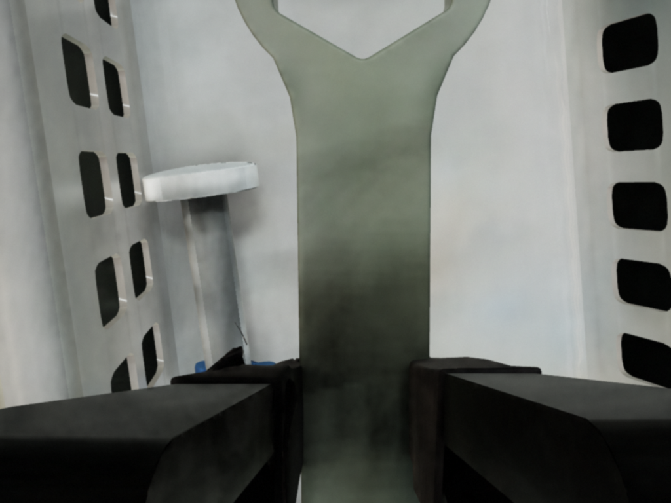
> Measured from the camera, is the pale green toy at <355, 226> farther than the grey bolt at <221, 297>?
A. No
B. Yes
A
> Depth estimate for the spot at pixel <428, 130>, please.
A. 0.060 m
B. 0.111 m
B
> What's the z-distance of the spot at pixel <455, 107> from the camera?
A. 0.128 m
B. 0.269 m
B
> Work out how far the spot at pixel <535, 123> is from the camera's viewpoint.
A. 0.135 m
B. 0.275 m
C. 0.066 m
B
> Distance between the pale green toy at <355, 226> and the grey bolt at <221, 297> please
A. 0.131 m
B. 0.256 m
A
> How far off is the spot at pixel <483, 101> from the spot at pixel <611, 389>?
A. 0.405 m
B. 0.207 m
B
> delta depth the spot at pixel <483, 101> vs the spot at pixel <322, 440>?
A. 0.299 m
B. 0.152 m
B
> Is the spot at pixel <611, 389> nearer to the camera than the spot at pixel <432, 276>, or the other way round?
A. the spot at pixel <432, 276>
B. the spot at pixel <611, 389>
B
